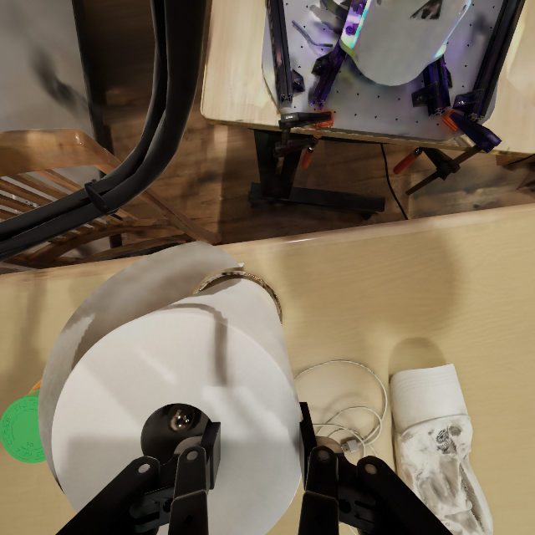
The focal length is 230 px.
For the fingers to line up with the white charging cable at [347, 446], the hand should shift 14.5 cm to the right.
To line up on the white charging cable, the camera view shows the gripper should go down.
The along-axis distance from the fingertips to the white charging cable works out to 25.1 cm.
